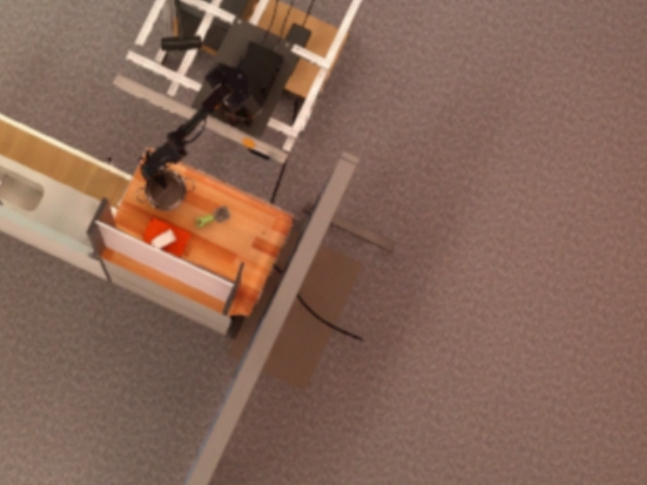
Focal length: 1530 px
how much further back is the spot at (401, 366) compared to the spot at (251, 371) Depth difference is 0.90 metres.
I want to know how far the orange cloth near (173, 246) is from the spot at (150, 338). That's roughly 0.64 metres.
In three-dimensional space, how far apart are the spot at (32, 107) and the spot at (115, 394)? Around 0.84 metres.
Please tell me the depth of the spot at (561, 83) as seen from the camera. Looks like 4.49 metres.
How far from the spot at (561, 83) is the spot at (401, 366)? Approximately 0.96 metres.
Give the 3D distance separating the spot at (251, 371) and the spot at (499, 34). Roughly 1.54 metres in a straight line.
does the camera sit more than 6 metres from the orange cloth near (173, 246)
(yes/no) No.
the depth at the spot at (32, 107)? 4.34 metres.
